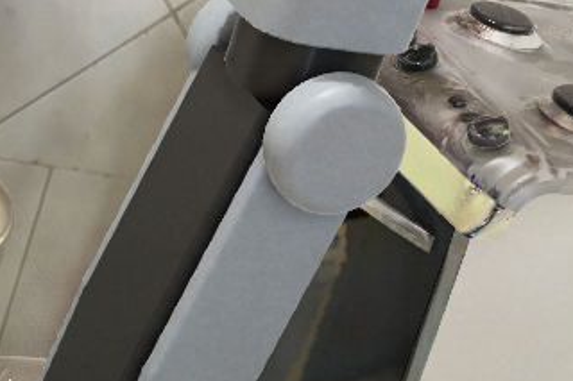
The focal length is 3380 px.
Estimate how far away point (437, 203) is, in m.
3.537
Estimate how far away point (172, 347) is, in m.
3.340
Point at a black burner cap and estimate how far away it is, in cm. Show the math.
Position in the image: (525, 25)
Edges: (471, 7), (533, 28)
Span in the image = √((533 − 471)² + (28 − 7)²) = 65 px
True span ≈ 7.4 cm
Depth = focal length × true span / span in the image = 3380 × 7.4 / 65 = 384.8 cm
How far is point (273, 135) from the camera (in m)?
3.264
